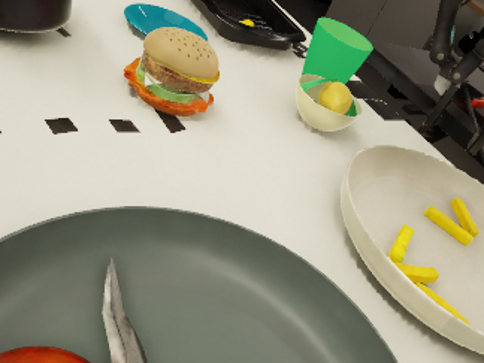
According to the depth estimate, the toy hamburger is 400 millimetres from the camera.
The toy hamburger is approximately 81 millimetres in width.
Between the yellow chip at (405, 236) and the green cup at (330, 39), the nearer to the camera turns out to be the yellow chip.
